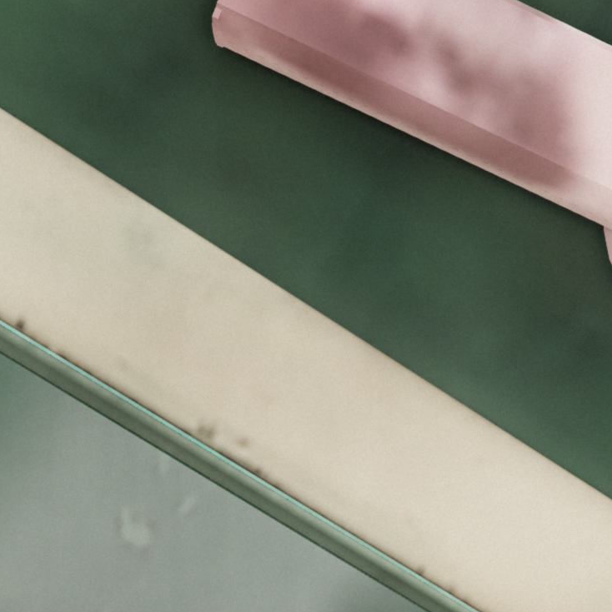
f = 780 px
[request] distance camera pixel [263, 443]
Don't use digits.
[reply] eight inches
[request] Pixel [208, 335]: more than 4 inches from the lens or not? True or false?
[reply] true
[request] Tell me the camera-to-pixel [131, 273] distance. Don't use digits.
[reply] eight inches
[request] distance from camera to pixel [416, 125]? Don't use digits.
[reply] seven inches
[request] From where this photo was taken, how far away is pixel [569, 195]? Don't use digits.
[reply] seven inches
